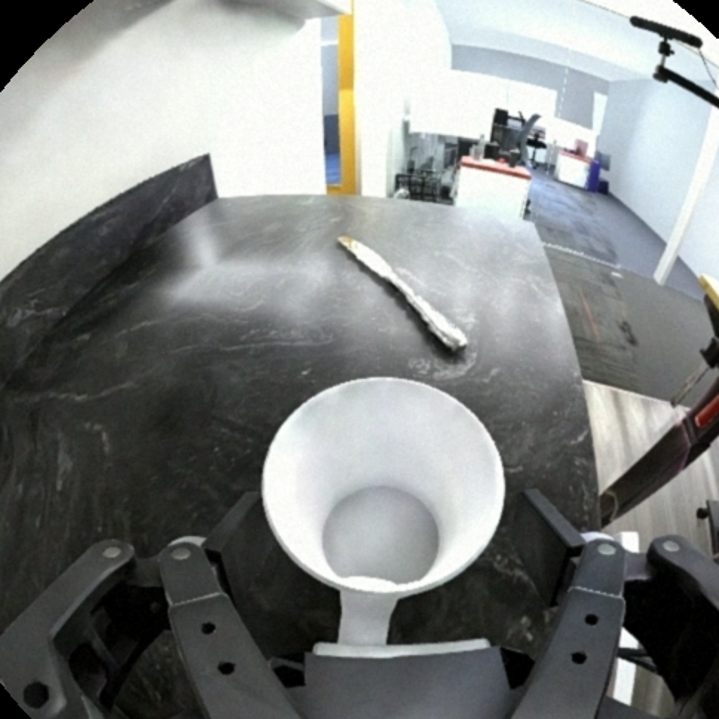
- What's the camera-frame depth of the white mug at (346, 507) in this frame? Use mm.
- Approximately 159mm.
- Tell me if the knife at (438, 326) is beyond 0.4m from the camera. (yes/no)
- no
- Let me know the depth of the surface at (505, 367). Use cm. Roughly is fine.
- Estimated at 23cm.
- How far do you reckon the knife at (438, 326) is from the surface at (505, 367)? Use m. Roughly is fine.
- About 0.06m apart.
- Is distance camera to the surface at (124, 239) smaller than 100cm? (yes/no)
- yes
